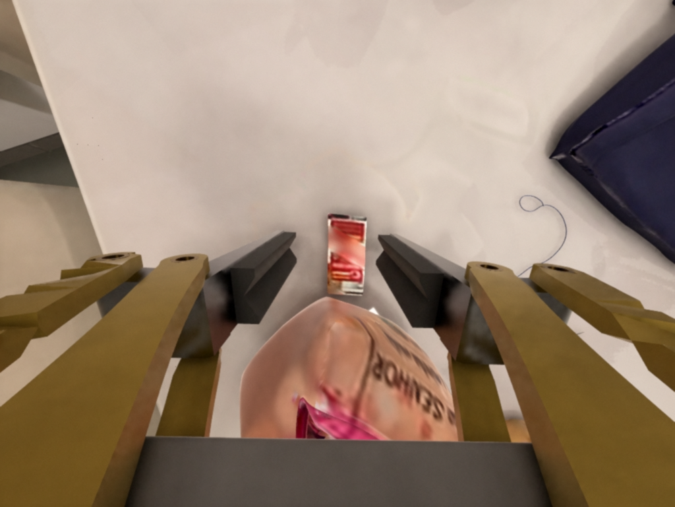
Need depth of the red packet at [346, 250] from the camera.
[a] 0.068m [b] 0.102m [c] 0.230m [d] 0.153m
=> d
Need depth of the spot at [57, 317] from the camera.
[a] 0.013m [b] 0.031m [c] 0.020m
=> b
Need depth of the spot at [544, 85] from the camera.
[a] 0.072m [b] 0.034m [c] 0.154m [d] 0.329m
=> c
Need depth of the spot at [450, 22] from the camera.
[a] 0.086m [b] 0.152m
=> b
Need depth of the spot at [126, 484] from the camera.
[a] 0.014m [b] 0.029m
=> a
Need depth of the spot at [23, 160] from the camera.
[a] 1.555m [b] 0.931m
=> b
